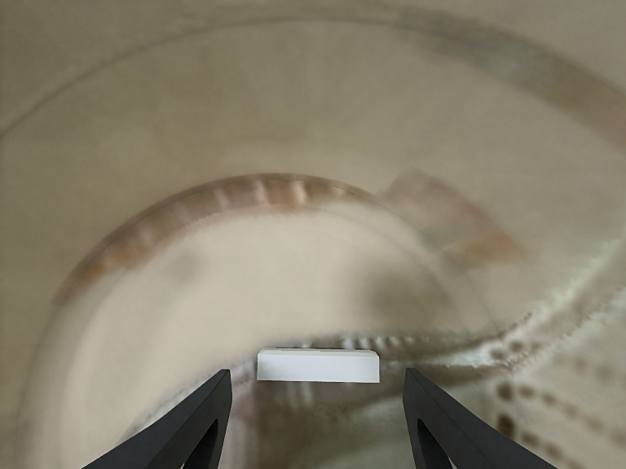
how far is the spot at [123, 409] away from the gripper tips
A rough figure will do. 9 centimeters.
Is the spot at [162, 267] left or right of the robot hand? Left.
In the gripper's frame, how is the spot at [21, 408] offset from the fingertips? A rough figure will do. Left by 12 centimeters, down by 2 centimeters, forward by 1 centimeter.
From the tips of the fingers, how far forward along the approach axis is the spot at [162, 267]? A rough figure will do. 4 centimeters.
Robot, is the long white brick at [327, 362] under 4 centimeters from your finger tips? Yes.
